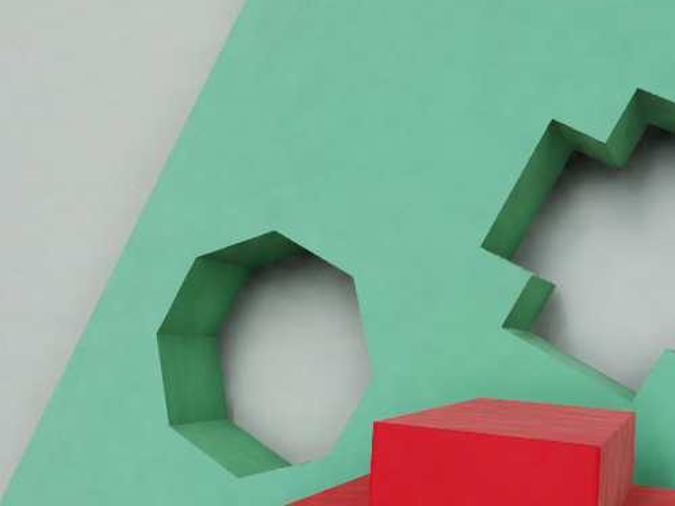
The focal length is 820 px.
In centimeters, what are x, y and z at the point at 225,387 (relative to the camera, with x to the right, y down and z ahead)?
(-2.4, 2.9, 17.7)

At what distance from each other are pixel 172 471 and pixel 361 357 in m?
0.04

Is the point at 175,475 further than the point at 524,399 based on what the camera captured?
Yes

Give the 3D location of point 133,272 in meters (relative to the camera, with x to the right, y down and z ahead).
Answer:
(-0.041, 0.004, 0.163)

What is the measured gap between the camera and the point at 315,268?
171 mm

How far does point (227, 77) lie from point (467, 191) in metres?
0.05

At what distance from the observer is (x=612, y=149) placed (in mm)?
132

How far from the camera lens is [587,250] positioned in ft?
0.48

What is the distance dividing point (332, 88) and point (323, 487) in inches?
2.78

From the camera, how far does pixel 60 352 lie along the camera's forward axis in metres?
0.20

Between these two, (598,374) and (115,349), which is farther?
(115,349)

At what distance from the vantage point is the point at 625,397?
0.405 feet

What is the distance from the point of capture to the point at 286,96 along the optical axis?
0.15 m

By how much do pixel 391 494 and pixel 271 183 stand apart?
0.285 ft

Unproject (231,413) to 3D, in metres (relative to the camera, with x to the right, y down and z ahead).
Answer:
(-0.023, 0.035, 0.176)

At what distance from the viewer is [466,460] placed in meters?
0.07

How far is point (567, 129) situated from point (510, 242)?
0.077 feet

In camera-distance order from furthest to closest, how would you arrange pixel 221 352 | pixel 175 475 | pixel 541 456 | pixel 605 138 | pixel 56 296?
pixel 56 296
pixel 221 352
pixel 175 475
pixel 605 138
pixel 541 456

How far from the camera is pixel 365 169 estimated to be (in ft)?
0.47

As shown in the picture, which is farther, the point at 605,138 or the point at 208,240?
the point at 208,240

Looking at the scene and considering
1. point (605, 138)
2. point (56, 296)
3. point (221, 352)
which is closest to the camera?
point (605, 138)

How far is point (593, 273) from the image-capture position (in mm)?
147

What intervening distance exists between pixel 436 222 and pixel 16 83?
13.2 centimetres
